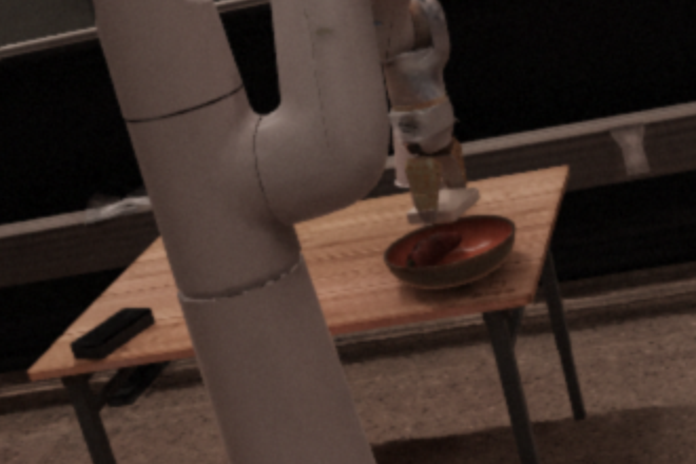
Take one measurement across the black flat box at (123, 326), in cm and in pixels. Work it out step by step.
Physical span ≈ 14.1 cm
Endpoints: (76, 358), (151, 308)
Span in the image = √((151 - 76)² + (358 - 308)²) = 90 px
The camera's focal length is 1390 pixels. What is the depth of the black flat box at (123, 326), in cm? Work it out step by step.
Depth = focal length × physical span / span in the image = 1390 × 14.1 / 90 = 217.8 cm
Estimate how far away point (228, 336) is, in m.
1.603
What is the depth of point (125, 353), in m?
2.094
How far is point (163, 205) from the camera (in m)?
1.574
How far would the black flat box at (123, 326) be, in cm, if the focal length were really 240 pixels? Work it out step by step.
Depth = focal length × physical span / span in the image = 240 × 14.1 / 90 = 37.6 cm
